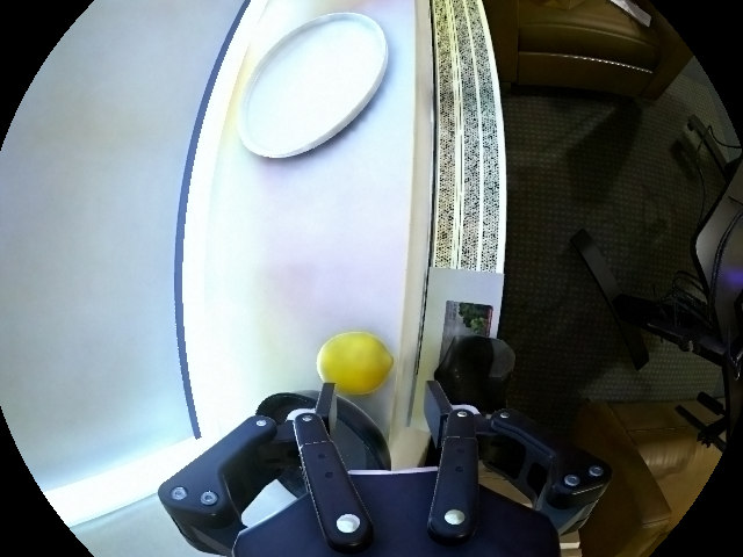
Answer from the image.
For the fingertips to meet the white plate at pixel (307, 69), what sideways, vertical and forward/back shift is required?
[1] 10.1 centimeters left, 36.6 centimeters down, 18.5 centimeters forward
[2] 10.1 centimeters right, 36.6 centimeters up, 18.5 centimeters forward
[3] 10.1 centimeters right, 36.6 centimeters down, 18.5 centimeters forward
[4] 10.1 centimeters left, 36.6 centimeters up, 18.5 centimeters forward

4

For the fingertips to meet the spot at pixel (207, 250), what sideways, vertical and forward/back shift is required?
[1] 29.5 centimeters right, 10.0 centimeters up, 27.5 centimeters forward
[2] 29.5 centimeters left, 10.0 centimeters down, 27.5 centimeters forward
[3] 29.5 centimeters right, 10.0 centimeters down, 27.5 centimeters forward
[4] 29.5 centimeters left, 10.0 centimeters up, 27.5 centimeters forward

4

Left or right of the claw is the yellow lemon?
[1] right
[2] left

2

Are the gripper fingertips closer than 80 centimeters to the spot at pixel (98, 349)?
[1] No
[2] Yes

2

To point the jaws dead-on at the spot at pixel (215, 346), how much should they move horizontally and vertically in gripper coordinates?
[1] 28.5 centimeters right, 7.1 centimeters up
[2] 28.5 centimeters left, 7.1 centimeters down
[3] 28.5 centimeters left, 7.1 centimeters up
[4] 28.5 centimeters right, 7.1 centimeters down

2

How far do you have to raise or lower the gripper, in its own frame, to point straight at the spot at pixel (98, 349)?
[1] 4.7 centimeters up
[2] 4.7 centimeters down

2

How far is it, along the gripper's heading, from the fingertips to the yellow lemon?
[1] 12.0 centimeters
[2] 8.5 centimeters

2

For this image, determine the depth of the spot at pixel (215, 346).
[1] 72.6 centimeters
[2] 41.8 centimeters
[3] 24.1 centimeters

2

